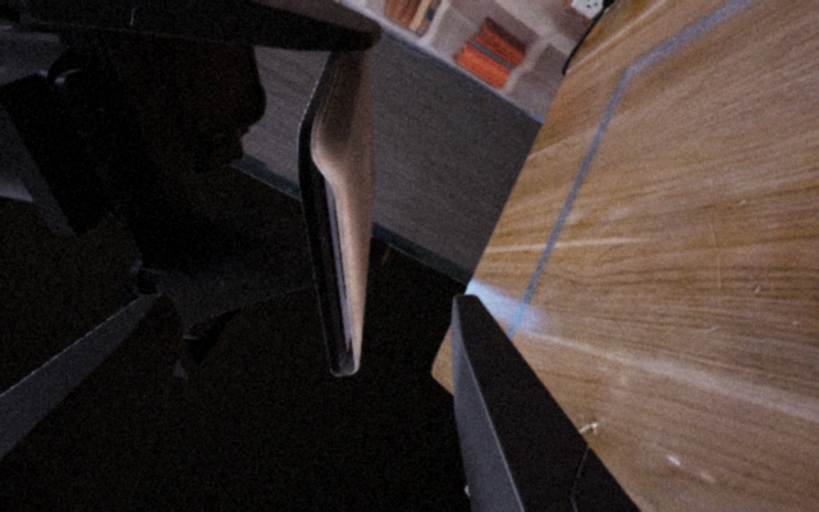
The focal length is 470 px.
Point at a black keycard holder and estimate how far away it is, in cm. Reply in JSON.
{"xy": [341, 138], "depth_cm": 8.9}
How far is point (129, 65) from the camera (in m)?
0.139
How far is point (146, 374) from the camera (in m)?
0.077
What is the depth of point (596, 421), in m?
0.357
